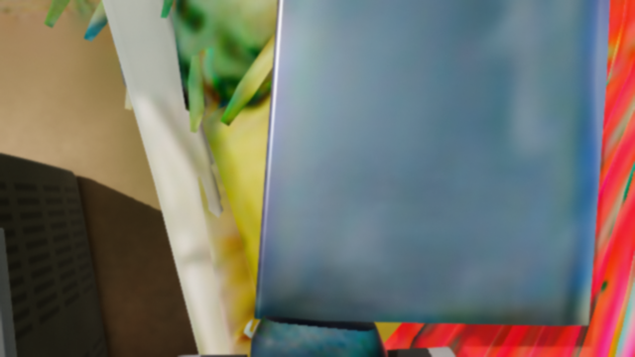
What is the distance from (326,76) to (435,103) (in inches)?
0.91

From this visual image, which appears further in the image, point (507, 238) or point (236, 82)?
point (236, 82)

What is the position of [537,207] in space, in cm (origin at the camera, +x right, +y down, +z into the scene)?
(4.5, 0.6, 7.6)

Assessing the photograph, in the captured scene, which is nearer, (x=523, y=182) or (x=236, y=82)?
(x=523, y=182)

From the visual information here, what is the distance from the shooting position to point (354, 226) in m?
0.077

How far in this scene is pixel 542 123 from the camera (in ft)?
0.250

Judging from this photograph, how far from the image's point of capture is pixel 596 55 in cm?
7.7

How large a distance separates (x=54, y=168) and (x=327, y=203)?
416mm

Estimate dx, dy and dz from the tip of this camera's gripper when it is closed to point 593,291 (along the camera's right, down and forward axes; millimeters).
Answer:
(88, -10, 34)

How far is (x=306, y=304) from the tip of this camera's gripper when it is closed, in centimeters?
2.1

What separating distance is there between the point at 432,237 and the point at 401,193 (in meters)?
0.011

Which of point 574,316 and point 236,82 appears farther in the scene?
point 236,82

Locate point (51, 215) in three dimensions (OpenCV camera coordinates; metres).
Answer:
(-0.258, 0.036, 0.360)

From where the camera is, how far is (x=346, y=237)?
77 millimetres

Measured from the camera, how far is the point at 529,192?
7.6 centimetres

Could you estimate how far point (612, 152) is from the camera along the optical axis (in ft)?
0.384

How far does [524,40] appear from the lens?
0.252 feet

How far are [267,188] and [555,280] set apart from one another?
0.061 metres

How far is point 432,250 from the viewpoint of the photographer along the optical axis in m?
0.076

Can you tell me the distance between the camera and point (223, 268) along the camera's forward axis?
0.465 ft

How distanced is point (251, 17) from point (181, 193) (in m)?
0.071

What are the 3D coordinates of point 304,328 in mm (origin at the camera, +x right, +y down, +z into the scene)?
(-3, 29, 73)

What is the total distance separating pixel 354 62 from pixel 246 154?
7.3 centimetres

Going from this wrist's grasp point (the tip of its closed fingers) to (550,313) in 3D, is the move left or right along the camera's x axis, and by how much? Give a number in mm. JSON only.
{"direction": "right", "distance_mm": 48}
